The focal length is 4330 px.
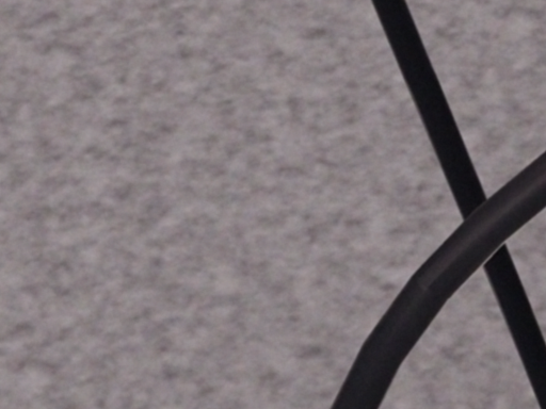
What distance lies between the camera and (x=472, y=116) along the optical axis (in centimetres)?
145.6

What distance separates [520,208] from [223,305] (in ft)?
3.286

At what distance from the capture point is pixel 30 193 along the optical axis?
4.766 ft

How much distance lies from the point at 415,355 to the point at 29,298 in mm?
132

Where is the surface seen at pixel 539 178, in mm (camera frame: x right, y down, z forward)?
(25, -2, 400)

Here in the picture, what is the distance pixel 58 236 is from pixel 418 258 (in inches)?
4.80

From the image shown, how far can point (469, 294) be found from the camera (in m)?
1.391

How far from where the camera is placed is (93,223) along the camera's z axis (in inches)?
56.60

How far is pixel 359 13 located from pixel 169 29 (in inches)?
2.63

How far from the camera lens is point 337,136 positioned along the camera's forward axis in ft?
4.778

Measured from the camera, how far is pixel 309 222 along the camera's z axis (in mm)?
1426

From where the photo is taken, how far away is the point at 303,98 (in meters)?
1.473

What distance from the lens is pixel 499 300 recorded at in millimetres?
598

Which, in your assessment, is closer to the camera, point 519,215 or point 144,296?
point 519,215

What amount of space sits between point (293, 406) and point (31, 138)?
0.167 metres

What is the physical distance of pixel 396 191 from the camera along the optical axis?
1.432 m

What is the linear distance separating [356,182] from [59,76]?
0.123 metres

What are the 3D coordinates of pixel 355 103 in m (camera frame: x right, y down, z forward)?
(0.028, -0.034, 1.468)

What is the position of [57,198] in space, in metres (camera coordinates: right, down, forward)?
(-0.072, -0.002, 1.449)
